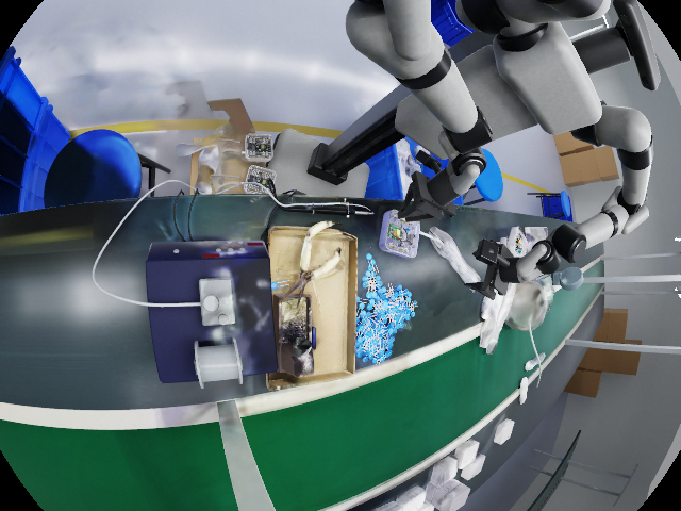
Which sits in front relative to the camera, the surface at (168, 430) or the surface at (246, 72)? The surface at (168, 430)
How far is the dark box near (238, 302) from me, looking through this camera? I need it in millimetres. ~345 millimetres
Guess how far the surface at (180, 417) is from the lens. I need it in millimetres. ~385 millimetres
